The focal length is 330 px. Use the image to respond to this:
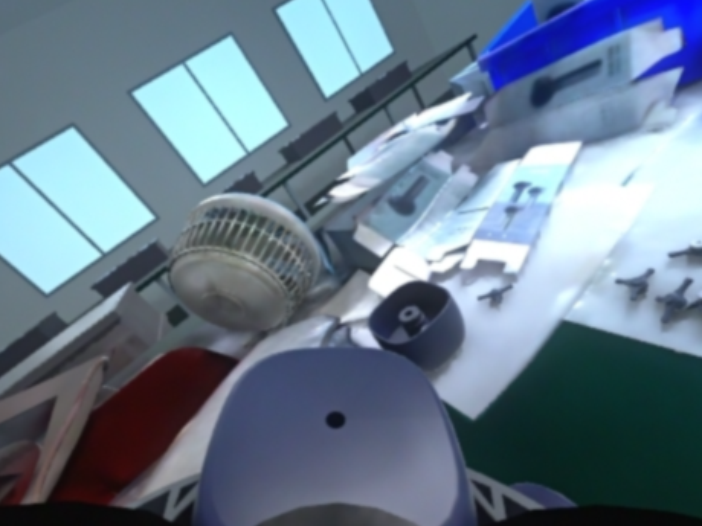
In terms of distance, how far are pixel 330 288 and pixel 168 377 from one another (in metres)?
0.29

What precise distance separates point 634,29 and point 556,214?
0.28m

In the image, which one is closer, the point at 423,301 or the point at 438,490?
the point at 438,490

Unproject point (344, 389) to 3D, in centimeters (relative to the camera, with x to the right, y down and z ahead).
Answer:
(-0.3, 4.4, 11.5)

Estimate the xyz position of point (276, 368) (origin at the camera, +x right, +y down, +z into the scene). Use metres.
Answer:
(-0.029, 0.040, 0.124)

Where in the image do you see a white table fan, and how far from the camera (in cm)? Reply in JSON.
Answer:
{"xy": [232, 298], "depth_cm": 48.0}

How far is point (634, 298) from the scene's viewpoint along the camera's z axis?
0.28 meters

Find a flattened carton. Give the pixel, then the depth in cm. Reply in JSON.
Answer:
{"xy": [397, 151], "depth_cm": 61.1}

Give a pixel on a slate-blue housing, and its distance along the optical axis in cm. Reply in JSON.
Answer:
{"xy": [437, 346], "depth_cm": 32.3}

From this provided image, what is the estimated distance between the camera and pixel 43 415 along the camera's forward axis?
34.11 inches

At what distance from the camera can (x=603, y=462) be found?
22.0 cm

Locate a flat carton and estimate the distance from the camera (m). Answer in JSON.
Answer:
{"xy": [510, 241], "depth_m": 0.418}

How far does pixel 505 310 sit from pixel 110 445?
1.706ft

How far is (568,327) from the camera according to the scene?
308 mm

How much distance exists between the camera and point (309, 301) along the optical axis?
599mm

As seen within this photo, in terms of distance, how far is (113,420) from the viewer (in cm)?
44.2

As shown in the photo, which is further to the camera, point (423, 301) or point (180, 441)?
point (423, 301)

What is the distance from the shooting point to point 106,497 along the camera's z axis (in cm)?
37.4

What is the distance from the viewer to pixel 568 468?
0.743ft

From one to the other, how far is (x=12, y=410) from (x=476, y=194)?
0.76 meters

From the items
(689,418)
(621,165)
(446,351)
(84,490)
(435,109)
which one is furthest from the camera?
(435,109)
